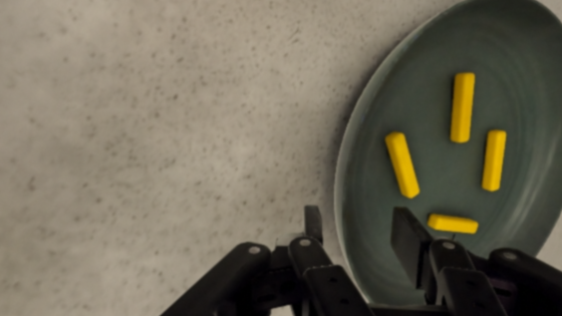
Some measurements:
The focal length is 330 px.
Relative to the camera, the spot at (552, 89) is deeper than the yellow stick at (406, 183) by 0.040 m.
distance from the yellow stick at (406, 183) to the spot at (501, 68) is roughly 0.133 m
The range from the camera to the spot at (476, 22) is 0.233 m.
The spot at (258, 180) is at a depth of 0.209 m.
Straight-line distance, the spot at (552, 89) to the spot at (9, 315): 0.410 m.
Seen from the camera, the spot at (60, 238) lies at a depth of 0.172 m.
